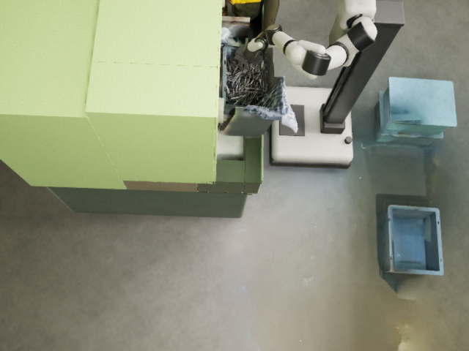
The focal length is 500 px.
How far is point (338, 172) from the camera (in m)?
3.023
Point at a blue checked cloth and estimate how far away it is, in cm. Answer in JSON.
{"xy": [288, 118], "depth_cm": 190.8}
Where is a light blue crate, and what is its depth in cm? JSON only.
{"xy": [423, 96], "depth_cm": 283.3}
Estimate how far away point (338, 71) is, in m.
3.250
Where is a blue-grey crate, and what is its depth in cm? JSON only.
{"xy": [404, 246], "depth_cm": 289.2}
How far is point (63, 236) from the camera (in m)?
2.821
